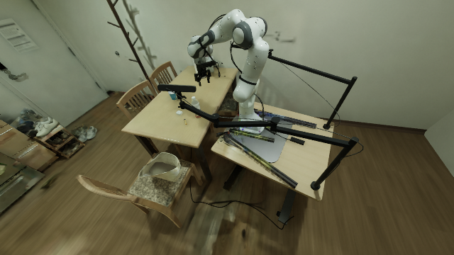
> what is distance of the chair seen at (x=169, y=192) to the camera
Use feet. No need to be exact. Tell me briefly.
It's roughly 4 feet from the lens.
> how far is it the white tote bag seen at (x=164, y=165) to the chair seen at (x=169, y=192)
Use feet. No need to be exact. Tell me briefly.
1 foot
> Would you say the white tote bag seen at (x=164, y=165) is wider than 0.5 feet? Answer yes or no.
Yes
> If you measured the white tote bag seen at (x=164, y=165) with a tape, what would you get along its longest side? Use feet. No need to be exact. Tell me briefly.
Somewhere around 1 foot.
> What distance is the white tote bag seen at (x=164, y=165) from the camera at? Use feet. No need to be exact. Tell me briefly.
Close to 5 feet.
